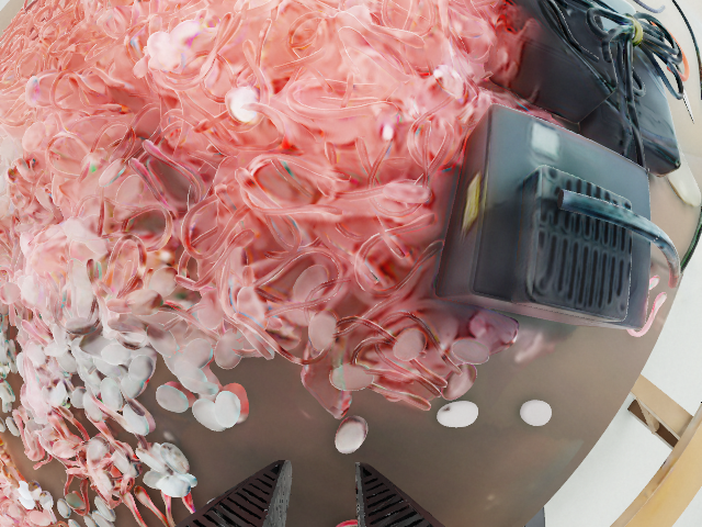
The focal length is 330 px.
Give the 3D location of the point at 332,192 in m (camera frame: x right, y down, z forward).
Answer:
(-0.006, -0.024, 0.110)

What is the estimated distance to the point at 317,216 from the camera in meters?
0.112

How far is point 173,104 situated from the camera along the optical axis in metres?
0.107

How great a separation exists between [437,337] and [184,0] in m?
0.190

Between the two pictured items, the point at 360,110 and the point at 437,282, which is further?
the point at 437,282

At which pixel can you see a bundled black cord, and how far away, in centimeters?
(630, 25), 9.5 centimeters

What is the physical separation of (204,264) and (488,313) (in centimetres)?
11.8

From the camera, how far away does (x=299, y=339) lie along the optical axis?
0.421 ft

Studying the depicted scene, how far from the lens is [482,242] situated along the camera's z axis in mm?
88

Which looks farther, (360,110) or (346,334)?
(346,334)

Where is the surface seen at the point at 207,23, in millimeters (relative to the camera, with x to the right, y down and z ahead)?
(-57, -95, 97)

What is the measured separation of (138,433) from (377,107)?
0.566 ft

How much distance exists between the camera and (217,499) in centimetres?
7.3

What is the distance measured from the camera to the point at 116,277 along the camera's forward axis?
12.0 cm

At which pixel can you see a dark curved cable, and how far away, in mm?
(676, 269), 79 mm

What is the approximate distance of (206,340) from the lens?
0.124 m

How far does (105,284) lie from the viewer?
0.380ft

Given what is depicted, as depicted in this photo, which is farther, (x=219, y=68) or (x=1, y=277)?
(x=1, y=277)

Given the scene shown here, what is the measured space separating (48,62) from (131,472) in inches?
9.26
